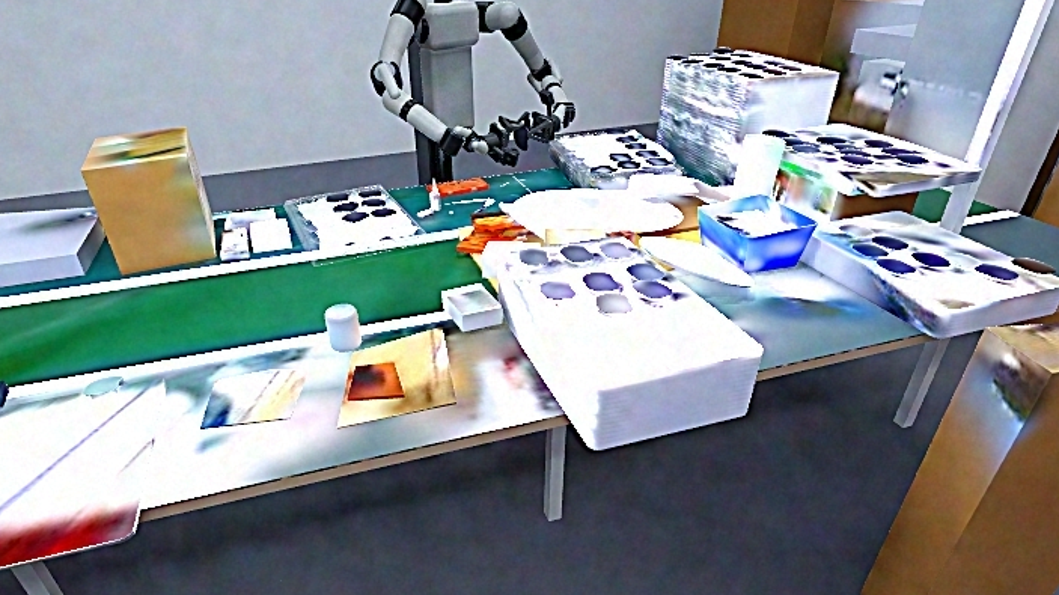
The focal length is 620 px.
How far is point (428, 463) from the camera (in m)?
2.10
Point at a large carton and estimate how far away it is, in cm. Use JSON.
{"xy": [149, 184], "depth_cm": 154.0}
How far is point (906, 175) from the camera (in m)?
1.50
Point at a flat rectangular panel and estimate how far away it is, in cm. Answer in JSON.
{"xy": [30, 512], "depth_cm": 93.2}
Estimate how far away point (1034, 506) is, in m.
1.27
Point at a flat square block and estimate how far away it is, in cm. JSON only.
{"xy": [36, 234], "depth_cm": 172.2}
